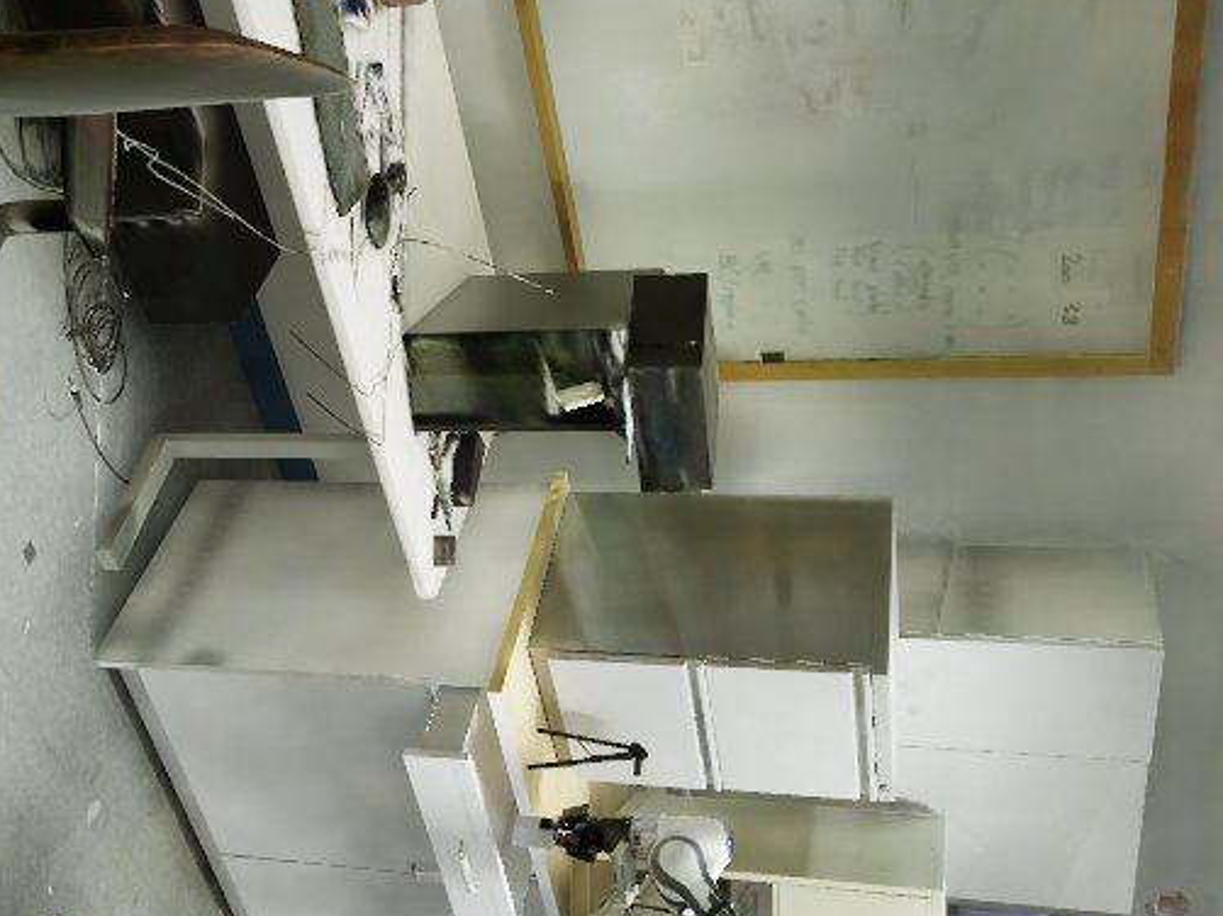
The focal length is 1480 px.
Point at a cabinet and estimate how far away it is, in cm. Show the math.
Pixel: (763, 693)
Opposite edges: (528, 643), (898, 648)
Span in the image = √((898 − 528)² + (648 − 643)²) = 370 px
Real span ≈ 69.8 cm
Depth = focal length × real span / span in the image = 1480 × 69.8 / 370 = 279.2 cm
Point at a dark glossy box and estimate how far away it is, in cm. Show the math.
Pixel: (493, 364)
Opposite edges: (406, 330), (625, 363)
Span in the image = √((625 − 406)² + (363 − 330)²) = 221 px
Real span ≈ 41.9 cm
Depth = focal length × real span / span in the image = 1480 × 41.9 / 221 = 280.6 cm
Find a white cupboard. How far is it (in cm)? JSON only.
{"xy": [951, 695], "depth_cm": 341.6}
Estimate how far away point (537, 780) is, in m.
2.99
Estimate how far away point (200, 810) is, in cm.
343.8
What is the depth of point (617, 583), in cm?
301.0
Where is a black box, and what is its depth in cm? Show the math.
Pixel: (683, 378)
Opposite edges: (672, 272), (672, 491)
Span in the image = 491 − 272 = 219 px
Real span ≈ 40.6 cm
Depth = focal length × real span / span in the image = 1480 × 40.6 / 219 = 274.4 cm
